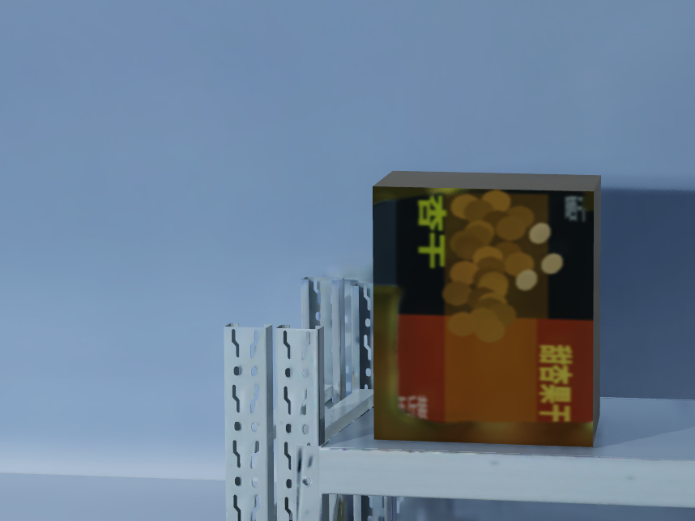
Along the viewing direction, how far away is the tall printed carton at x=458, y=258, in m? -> 3.11 m
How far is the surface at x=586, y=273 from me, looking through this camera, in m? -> 3.08 m
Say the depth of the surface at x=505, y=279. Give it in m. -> 3.10 m
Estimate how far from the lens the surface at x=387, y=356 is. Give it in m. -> 3.14 m
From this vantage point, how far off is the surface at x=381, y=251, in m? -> 3.13 m
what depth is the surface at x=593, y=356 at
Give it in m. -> 3.09 m
